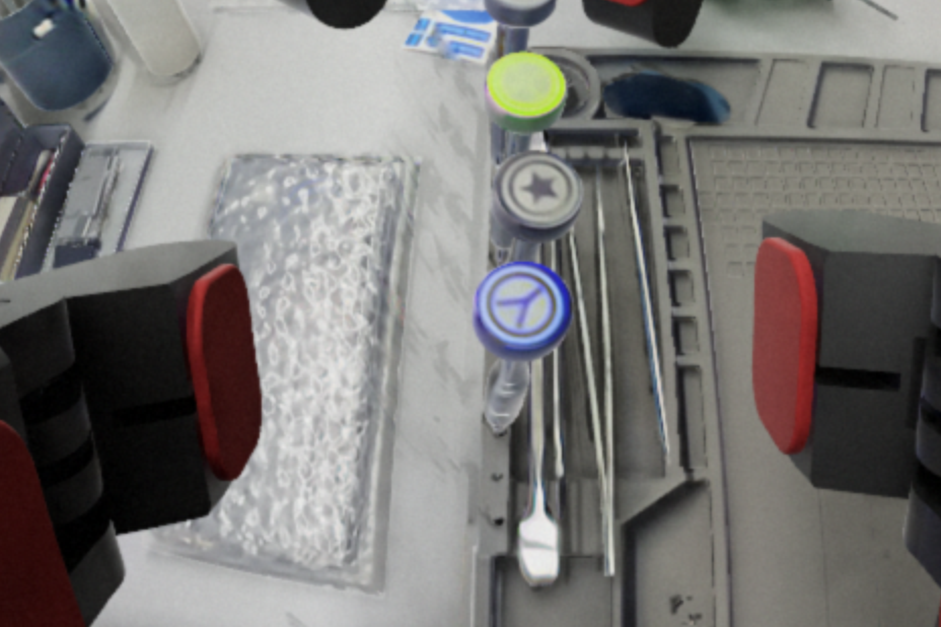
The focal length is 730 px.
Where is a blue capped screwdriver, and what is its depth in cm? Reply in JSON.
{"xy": [532, 311], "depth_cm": 13.7}
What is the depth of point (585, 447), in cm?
24.1
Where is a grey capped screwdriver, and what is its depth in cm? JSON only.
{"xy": [526, 203], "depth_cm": 14.9}
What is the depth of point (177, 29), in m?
0.323
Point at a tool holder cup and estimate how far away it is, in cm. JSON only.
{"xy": [59, 59], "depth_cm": 30.7}
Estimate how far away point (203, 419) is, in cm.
10.1
